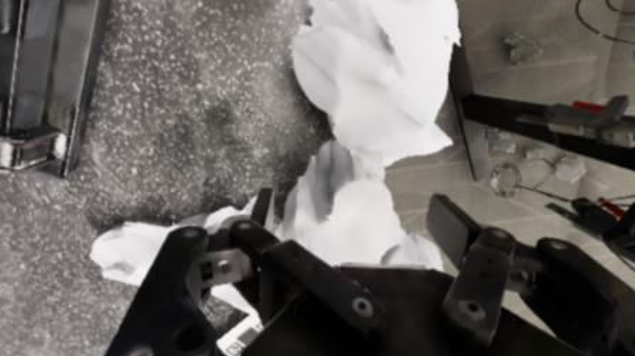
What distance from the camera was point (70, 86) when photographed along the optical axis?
17.9cm

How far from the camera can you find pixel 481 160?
3.852ft

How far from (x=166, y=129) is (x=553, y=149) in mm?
1486

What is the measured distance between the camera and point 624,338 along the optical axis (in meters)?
0.076

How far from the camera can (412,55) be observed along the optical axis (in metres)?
0.163

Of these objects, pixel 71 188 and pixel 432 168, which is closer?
pixel 71 188

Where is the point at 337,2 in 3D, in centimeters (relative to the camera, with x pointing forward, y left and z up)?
(16.6, -1.1, 10.2)

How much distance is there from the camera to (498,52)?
3.481 ft

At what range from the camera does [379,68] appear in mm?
149

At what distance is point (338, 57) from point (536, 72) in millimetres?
1290

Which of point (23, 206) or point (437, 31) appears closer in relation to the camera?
point (437, 31)

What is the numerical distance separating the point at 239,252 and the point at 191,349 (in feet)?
0.147

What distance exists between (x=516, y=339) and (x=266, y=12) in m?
0.207

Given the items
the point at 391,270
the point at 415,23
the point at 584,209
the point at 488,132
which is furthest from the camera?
the point at 488,132

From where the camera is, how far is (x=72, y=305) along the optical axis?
0.260 meters

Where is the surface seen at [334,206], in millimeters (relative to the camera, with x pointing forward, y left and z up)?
(154, -9, -15)

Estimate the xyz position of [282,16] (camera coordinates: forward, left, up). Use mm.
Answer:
(192, 24, 109)

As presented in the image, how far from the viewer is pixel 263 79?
0.674ft

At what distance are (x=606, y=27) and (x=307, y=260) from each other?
5.046ft

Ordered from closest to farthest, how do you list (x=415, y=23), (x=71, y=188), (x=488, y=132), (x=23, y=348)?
(x=415, y=23), (x=71, y=188), (x=23, y=348), (x=488, y=132)

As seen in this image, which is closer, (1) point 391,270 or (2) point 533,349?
(2) point 533,349

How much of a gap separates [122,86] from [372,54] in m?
0.173

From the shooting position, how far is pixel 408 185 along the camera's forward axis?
4.002 ft
